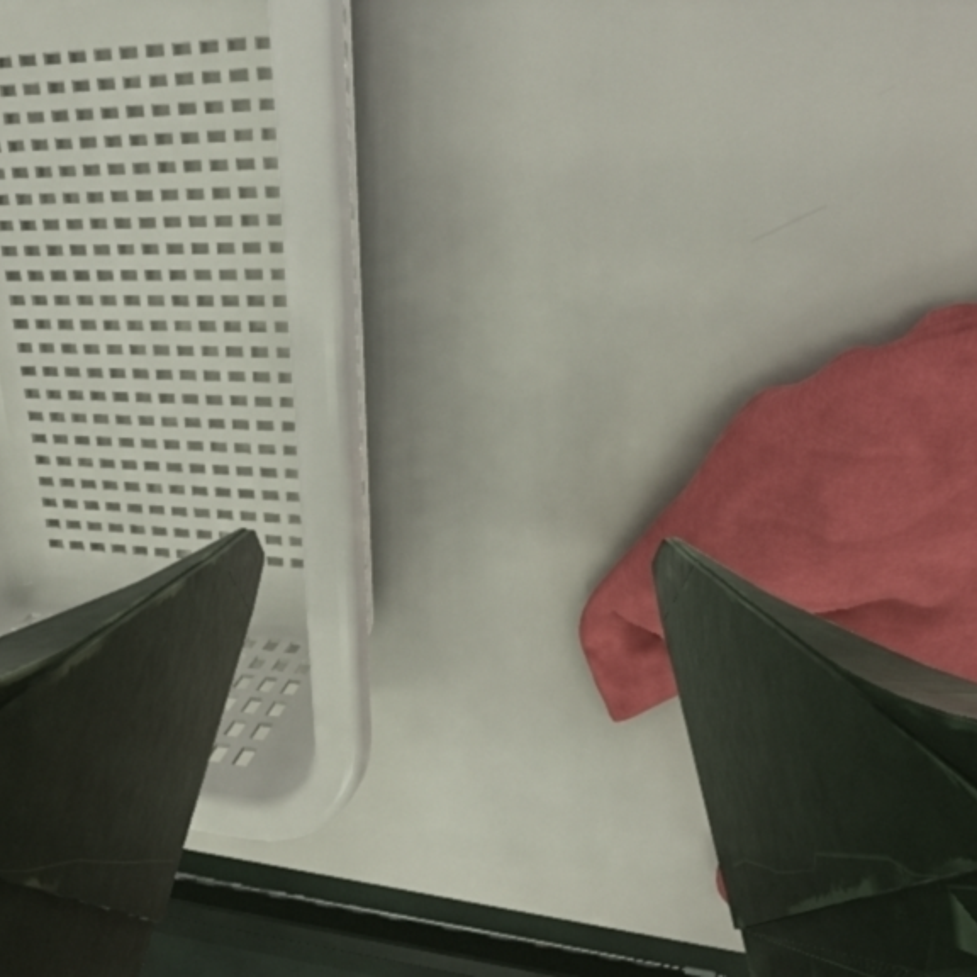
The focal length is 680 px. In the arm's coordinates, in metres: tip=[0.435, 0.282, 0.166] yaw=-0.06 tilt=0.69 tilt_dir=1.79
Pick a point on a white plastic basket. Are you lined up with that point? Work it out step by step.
White plastic basket: pixel (319, 285)
Spot straight below the gripper: (544, 414)
Error right in the picture ≈ -0.053 m
Error up in the picture ≈ 0.049 m
Picture right, in the arm's axes = (cos(yaw), sin(yaw)) = (cos(-0.06), sin(-0.06)) = (0.998, -0.060)
Picture up, in the arm's axes = (-sin(yaw), cos(yaw)) = (0.060, 0.998)
Move = error right × picture right + error up × picture up = -0.053 × (0.998, -0.060) + 0.049 × (0.060, 0.998) = (-0.050, 0.052) m
Goal = tip + move = (0.435, 0.282) + (-0.050, 0.052) = (0.385, 0.334) m
Length of the move = √((-0.050)² + 0.052²) = 0.072 m
Lined up (within 0.02 m)? 0.072 ≥ 0.02, so no
